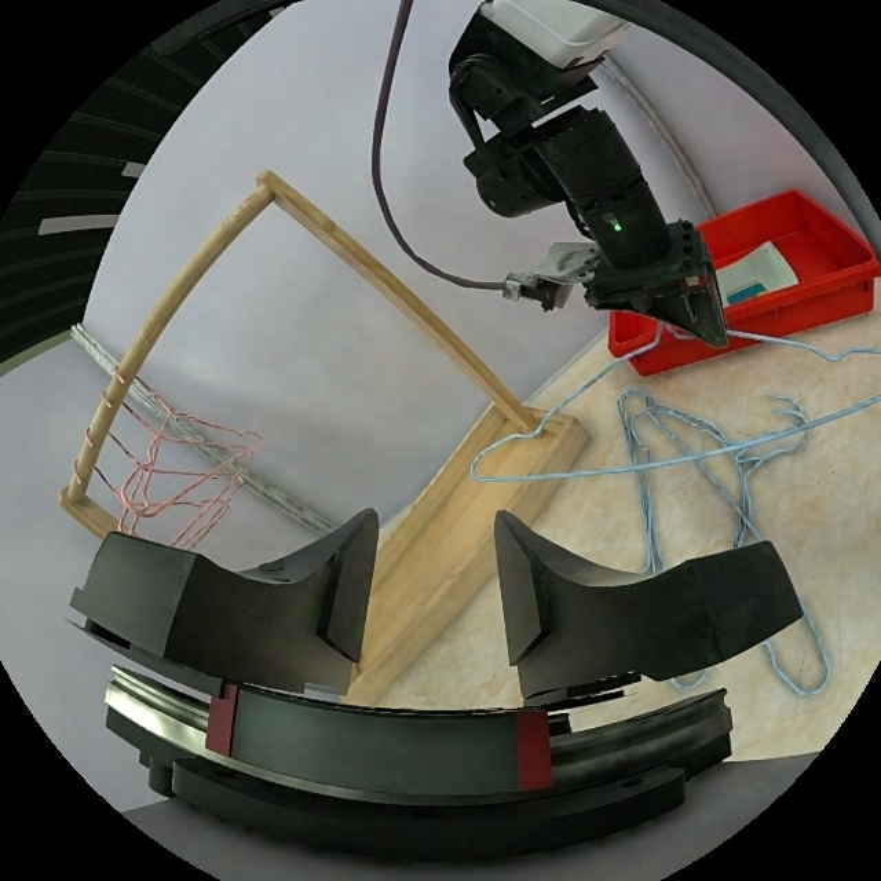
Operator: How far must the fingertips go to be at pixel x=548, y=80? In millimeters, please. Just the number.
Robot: 218
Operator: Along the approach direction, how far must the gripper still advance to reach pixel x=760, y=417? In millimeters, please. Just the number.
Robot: 124
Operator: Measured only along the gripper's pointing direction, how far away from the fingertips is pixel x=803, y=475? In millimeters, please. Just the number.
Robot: 32
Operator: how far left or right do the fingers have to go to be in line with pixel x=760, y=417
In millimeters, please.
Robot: right 366
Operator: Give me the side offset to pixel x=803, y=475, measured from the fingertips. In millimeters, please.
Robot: right 357
